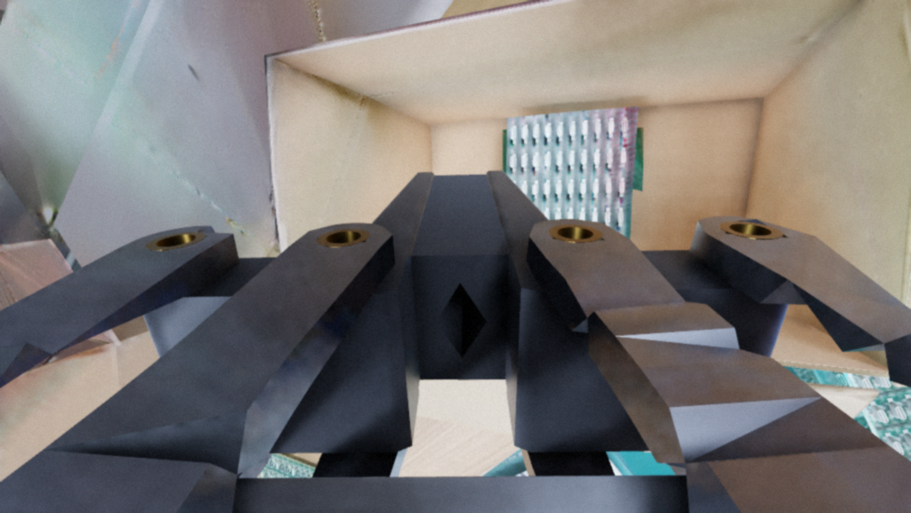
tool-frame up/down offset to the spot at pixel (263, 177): down by 58 millimeters
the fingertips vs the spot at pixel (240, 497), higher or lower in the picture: higher
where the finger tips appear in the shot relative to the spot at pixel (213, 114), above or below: below
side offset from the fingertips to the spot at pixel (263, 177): left by 207 millimeters
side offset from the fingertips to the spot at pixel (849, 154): right by 138 millimeters
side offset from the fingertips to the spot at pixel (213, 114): left by 269 millimeters
